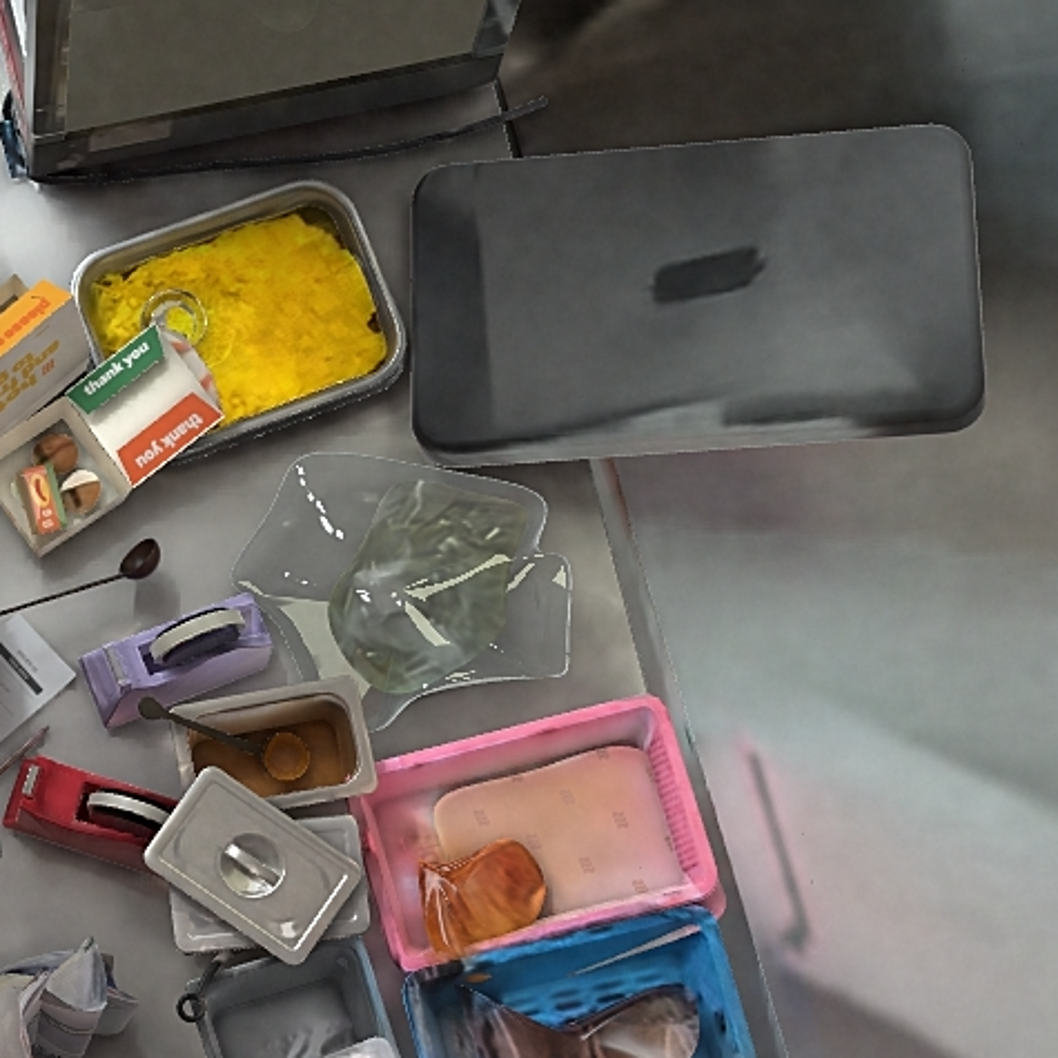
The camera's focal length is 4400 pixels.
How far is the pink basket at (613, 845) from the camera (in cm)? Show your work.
Real size ≈ 19.7 cm
Edge pixels: (504, 728), (557, 935)
Size in pixels = √((557 − 504)² + (935 − 728)²) = 214 px
Distance = focal length × real size ÷ size in pixels = 4400 × 19.7 ÷ 214 = 405.0 cm
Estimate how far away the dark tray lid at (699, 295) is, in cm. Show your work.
Real size ≈ 53.5 cm
Edge pixels: (412, 315), (979, 276)
Size in pixels = √((979 − 412)² + (315 − 276)²) = 568 px
Distance = focal length × real size ÷ size in pixels = 4400 × 53.5 ÷ 568 = 414.4 cm
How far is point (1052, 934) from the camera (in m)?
4.11
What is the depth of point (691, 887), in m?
4.04
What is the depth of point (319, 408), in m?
4.19
